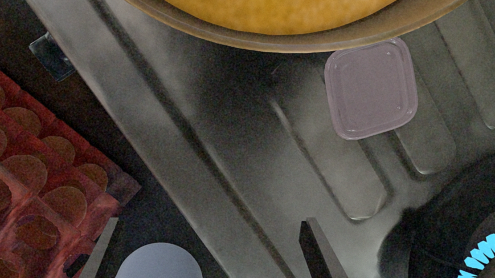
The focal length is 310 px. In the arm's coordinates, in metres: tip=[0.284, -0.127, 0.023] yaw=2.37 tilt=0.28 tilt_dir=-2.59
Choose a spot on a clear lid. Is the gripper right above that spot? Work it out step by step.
Clear lid: at (363, 108)
Spot straight below the gripper: (201, 163)
Gap right in the picture ≈ 0.143 m
Gap up in the picture ≈ 0.047 m
Picture right, in the arm's axes = (cos(yaw), sin(yaw)) = (cos(2.37), sin(2.37)) = (-0.717, 0.697)
Picture up, in the arm's axes = (-sin(yaw), cos(yaw)) = (-0.697, -0.717)
Move = gap right * picture right + gap up * picture up = 0.143 * (-0.717, 0.697) + 0.047 * (-0.697, -0.717) = (-0.135, 0.066) m
New position = tip + move = (0.284, -0.127) + (-0.135, 0.066) = (0.149, -0.061) m
Distance to move = sqrt((-0.135)^2 + 0.066^2) = 0.150 m
Lined up (within 0.02 m)? 0.150 >= 0.02, so no
